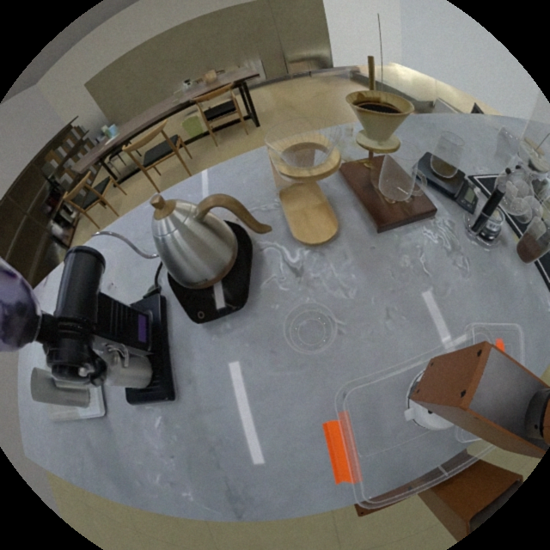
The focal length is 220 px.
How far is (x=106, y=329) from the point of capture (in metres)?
0.278

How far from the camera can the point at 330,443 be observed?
0.187m

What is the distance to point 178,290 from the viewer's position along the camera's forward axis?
0.419m

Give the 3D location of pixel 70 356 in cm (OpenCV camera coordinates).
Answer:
(-26.6, 10.5, 18.9)

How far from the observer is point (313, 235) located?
1.396 ft

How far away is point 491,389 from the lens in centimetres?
7.3

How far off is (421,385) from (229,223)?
1.446 feet

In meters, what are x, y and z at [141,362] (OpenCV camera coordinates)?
(-0.246, 0.160, 0.338)

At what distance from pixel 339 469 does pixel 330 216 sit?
1.408ft

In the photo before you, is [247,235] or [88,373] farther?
[247,235]

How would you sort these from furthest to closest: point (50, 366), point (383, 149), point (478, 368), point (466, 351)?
point (383, 149) → point (50, 366) → point (466, 351) → point (478, 368)

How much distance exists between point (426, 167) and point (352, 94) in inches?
11.55

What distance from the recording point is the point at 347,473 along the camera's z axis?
162 mm

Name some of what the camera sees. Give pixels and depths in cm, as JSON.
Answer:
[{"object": "glass server", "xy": [394, 185], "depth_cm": 37.3}, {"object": "glass dripper", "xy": [323, 131], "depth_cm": 27.6}, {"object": "silver kettle", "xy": [195, 265], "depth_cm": 34.7}, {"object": "black coffee grinder", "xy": [71, 322], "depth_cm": 21.5}, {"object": "wooden dripper stand", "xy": [311, 223], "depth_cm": 44.0}, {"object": "small clear glass", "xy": [312, 325], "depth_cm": 36.1}]

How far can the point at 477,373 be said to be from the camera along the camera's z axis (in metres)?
0.081

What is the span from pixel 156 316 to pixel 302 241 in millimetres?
332

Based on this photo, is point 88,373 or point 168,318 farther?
point 168,318

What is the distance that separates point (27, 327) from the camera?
139 millimetres
